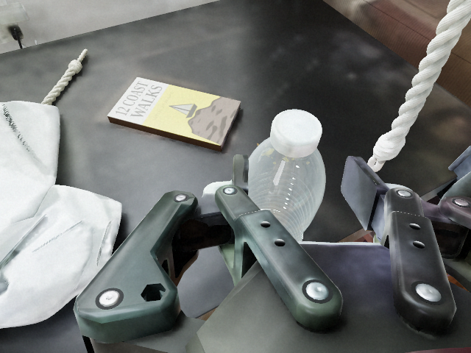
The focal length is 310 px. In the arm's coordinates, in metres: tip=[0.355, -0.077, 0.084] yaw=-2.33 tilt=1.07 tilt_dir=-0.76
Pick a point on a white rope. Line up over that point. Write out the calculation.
White rope: at (460, 11)
Spot straight below the gripper: (283, 206)
Gap right in the picture ≈ 0.076 m
Gap up in the picture ≈ 0.055 m
Picture right, in the arm's axes = (cos(yaw), sin(yaw)) = (cos(-2.33), sin(-2.33)) = (-0.688, -0.725)
Picture up, in the arm's axes = (-sin(yaw), cos(yaw)) = (0.725, -0.688)
Move = gap right · picture right + gap up · picture up = 0.076 · (-0.688, -0.725) + 0.055 · (0.725, -0.688) = (-0.012, -0.093) m
Target = tip + move = (0.355, -0.077) + (-0.012, -0.093) = (0.343, -0.170) m
Distance to move = √((-0.012)² + (-0.093)²) = 0.094 m
Lined up already (within 0.02 m)? 0.094 ≥ 0.02, so no
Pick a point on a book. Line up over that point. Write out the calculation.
Book: at (179, 112)
Spot straight below the gripper: (283, 206)
Gap right in the picture ≈ -0.114 m
Gap up in the picture ≈ 0.229 m
Picture right, in the arm's axes = (cos(yaw), sin(yaw)) = (cos(-2.33), sin(-2.33)) = (-0.688, -0.725)
Picture up, in the arm's axes = (-sin(yaw), cos(yaw)) = (0.725, -0.688)
Move = gap right · picture right + gap up · picture up = -0.114 · (-0.688, -0.725) + 0.229 · (0.725, -0.688) = (0.244, -0.075) m
Target = tip + move = (0.355, -0.077) + (0.244, -0.075) = (0.599, -0.152) m
Distance to move = √(0.244² + (-0.075)²) = 0.255 m
Lined up already (within 0.02 m)? 0.255 ≥ 0.02, so no
